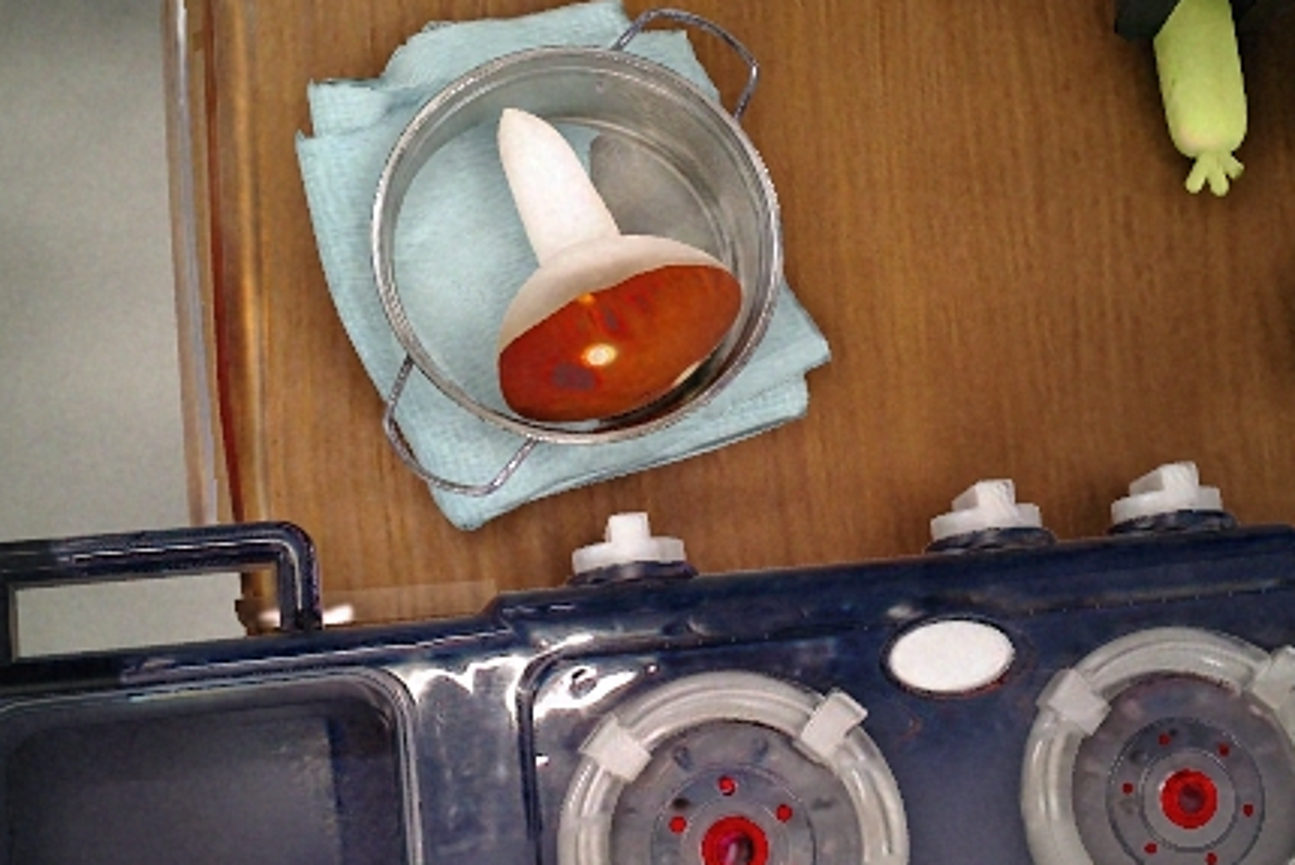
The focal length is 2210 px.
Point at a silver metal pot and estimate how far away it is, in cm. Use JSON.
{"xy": [652, 149], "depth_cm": 57.8}
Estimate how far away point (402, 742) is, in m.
0.51
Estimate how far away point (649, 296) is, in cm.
52.4
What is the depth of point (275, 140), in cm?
57.4
